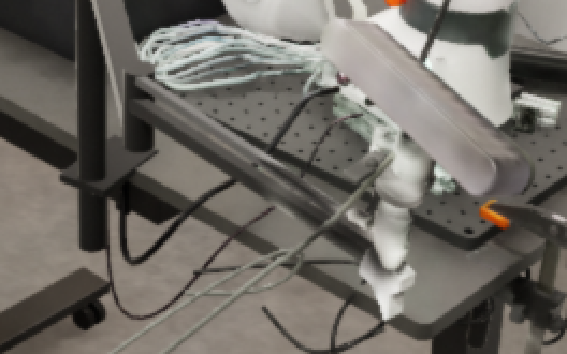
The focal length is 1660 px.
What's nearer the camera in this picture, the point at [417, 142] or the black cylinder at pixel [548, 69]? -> point at [417, 142]
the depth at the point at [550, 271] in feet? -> 5.7
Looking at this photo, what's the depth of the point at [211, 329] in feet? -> 9.8
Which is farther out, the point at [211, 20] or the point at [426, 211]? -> point at [211, 20]
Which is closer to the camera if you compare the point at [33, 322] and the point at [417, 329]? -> point at [417, 329]
